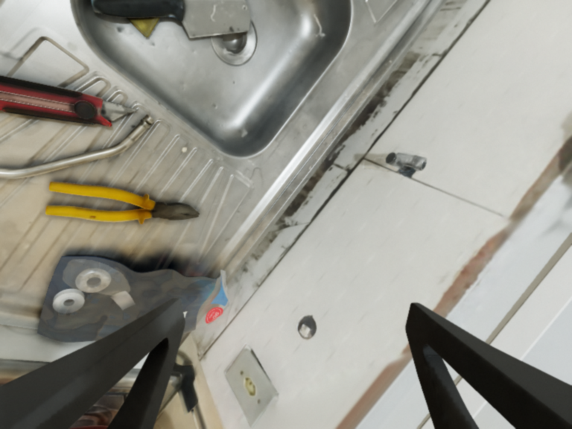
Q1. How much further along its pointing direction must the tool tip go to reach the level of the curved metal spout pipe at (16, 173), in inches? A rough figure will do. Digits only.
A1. 10

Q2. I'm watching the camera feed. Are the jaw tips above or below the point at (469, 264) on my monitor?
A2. Below.

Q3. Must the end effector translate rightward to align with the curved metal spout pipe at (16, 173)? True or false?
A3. False.

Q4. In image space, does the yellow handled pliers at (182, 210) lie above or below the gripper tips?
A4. Above.

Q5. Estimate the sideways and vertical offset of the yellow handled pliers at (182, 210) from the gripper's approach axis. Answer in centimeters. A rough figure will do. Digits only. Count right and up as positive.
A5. -20, -12

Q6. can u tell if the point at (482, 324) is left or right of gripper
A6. right

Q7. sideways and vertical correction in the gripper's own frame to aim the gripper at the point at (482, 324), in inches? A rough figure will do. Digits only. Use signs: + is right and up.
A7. 10, -8

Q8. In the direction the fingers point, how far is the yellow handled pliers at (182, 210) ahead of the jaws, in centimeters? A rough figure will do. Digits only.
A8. 37

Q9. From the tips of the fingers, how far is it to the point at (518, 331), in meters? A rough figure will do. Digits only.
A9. 0.36

